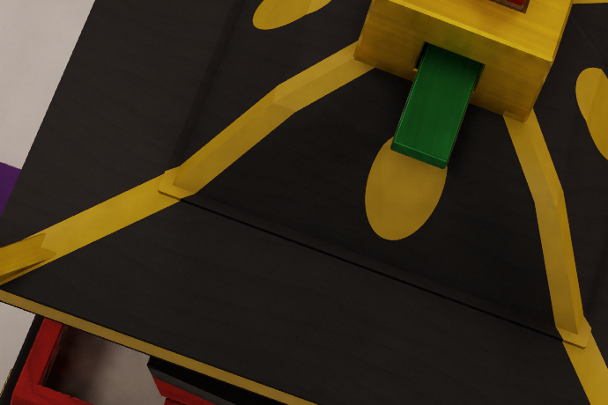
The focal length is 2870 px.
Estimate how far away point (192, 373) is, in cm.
52.3
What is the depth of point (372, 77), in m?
0.495
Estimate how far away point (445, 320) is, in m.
0.506
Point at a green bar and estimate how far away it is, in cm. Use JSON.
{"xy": [439, 114], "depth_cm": 48.5}
